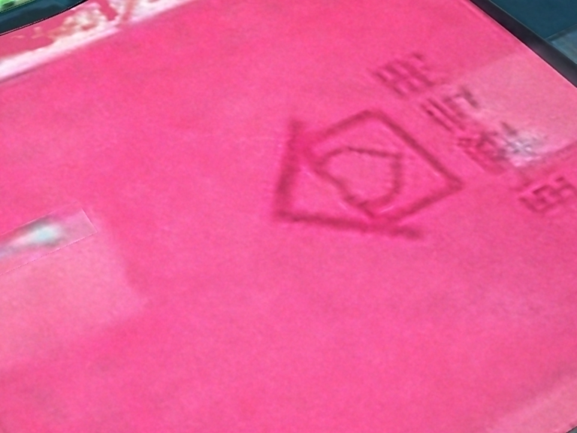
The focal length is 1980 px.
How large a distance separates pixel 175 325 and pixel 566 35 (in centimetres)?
24.0

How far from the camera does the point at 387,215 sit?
2.425ft

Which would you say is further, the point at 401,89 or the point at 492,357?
the point at 401,89

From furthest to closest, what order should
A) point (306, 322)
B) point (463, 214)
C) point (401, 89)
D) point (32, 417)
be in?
1. point (401, 89)
2. point (463, 214)
3. point (306, 322)
4. point (32, 417)

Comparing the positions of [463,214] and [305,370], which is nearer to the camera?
[305,370]

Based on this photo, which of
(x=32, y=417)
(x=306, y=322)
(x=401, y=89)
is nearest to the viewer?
(x=32, y=417)

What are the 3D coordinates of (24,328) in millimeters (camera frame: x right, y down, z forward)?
(-91, 38, 682)

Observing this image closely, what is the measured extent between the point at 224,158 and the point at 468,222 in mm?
96

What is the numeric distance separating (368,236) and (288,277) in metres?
0.038

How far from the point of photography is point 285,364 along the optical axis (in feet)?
2.234

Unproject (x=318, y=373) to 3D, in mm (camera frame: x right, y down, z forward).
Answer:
(10, 54, 679)

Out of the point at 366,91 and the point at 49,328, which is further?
the point at 366,91

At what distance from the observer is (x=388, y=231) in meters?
0.733

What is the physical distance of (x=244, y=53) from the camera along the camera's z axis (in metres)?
0.799

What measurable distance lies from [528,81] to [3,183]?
0.719ft

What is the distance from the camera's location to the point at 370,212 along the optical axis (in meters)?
0.739

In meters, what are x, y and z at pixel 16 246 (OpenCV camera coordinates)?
(-0.098, 0.011, 0.710)

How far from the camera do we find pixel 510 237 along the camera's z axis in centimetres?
73.7

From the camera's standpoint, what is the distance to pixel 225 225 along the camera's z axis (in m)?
0.727

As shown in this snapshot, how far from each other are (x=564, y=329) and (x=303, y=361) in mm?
96

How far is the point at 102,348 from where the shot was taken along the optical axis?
0.679 metres

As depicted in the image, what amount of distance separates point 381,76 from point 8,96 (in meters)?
0.149

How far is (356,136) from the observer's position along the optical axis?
769 millimetres
